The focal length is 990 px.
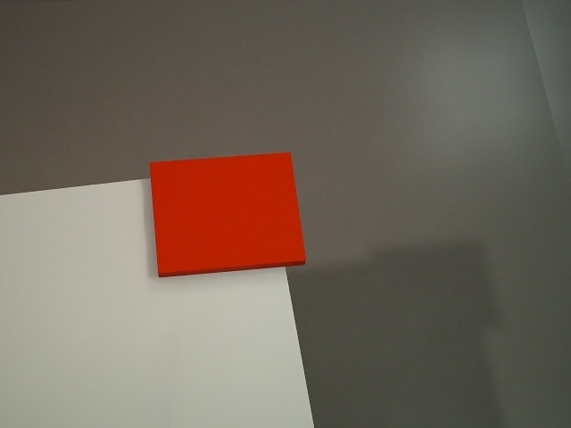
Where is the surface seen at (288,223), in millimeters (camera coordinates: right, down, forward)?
(3, 10, 1026)

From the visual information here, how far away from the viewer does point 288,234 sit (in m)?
1.020

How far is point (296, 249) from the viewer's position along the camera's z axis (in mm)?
1014

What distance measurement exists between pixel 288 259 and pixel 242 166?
0.376 feet

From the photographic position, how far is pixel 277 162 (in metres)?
1.053

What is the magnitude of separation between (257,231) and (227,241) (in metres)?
0.032

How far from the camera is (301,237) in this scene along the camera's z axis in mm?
1020

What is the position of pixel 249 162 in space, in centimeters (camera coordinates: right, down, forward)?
(-3.8, -5.4, 105.1)

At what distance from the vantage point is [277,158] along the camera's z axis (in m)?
1.056

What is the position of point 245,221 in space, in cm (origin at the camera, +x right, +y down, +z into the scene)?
(-4.1, 0.8, 102.2)

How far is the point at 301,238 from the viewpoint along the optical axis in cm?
102.0

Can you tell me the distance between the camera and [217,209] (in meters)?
1.025

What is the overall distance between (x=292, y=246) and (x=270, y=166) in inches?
3.69

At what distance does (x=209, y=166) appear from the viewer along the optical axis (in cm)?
104.5

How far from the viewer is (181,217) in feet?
3.341

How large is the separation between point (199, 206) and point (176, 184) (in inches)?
1.38

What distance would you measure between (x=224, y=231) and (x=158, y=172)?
9.5 cm
